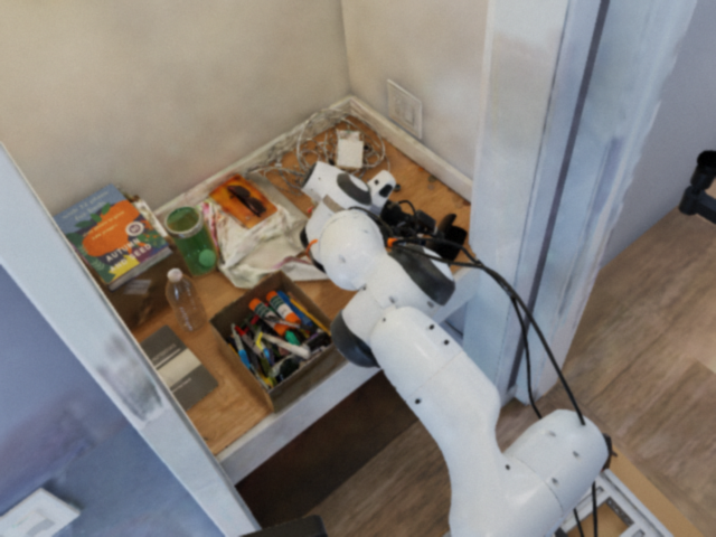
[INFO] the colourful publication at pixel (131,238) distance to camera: 143 cm
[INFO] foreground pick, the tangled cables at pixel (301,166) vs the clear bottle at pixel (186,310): The clear bottle
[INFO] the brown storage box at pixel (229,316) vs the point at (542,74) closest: The point at (542,74)
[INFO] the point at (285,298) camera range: 150 cm
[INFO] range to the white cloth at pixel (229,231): 166 cm
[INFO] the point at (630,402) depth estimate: 212 cm
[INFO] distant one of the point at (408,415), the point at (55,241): The point at (408,415)
